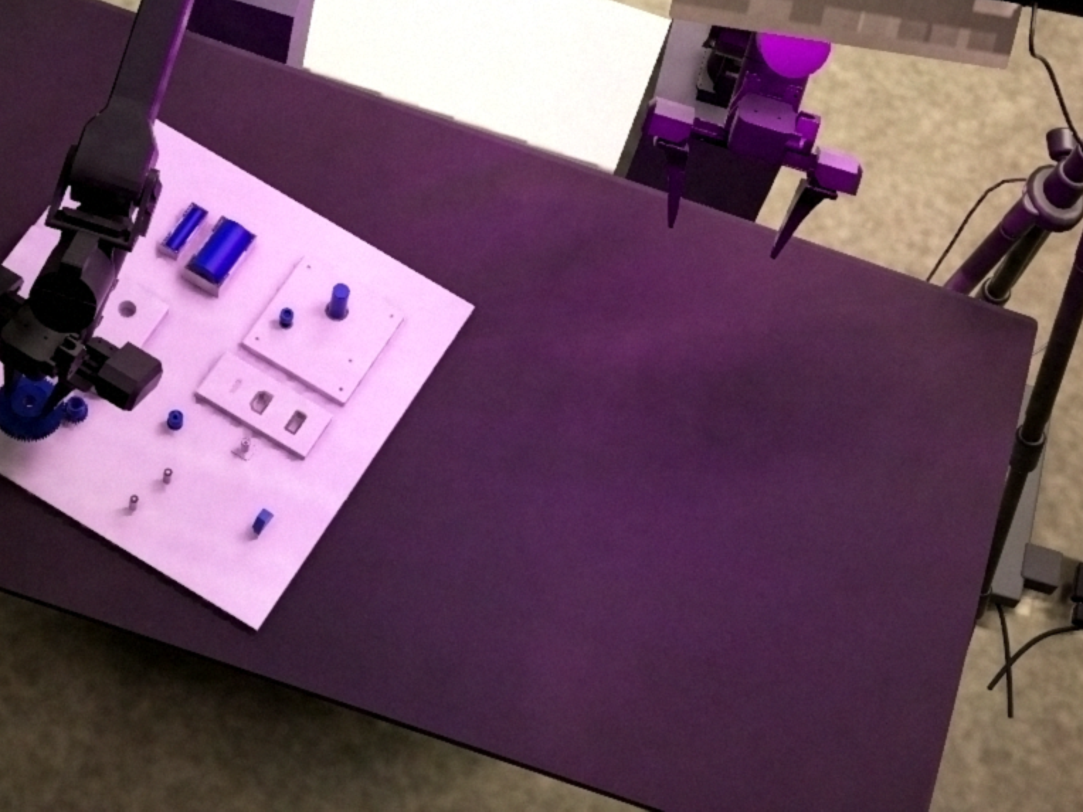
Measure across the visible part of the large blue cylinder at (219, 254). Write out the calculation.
Real size ≈ 6.0 cm
Endpoints: (203, 276), (241, 225)
Size in pixels = √((241 - 203)² + (276 - 225)²) = 64 px
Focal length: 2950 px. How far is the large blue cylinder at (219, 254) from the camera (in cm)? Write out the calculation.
Depth = focal length × real size / size in pixels = 2950 × 6.0 / 64 = 276.6 cm
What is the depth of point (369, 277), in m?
2.756
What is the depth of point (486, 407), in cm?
271.9
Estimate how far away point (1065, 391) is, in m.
3.803
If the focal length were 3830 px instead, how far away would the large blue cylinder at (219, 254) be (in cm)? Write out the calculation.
Depth = focal length × real size / size in pixels = 3830 × 6.0 / 64 = 359.1 cm
